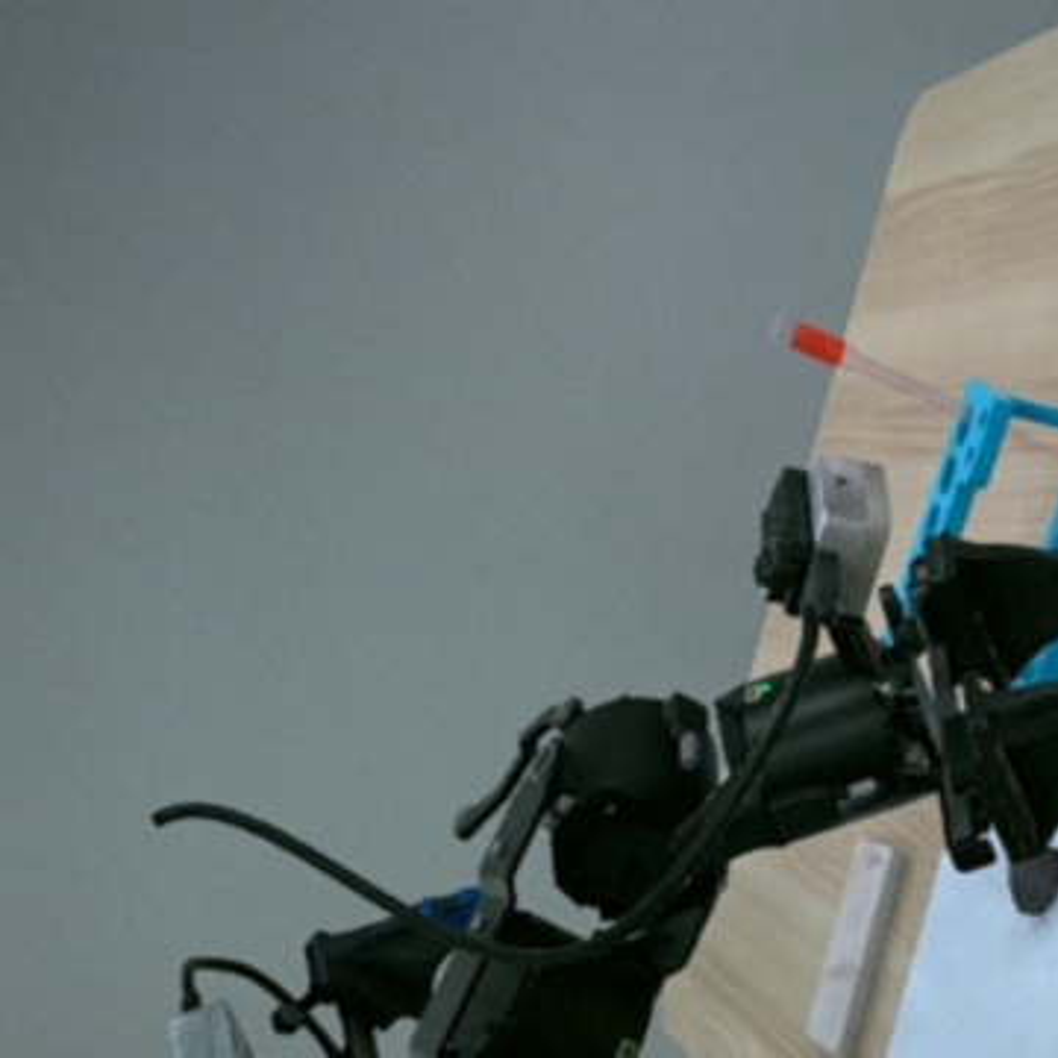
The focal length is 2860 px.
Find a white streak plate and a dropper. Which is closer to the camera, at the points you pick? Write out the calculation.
White streak plate: pixel (833, 1030), depth ≈ 136.8 cm
Dropper: pixel (800, 339), depth ≈ 118.3 cm
Compare the depths: 118.3 < 136.8
Closer: dropper
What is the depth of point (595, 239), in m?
2.257
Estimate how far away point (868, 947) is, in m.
1.356
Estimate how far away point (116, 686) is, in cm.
271.1
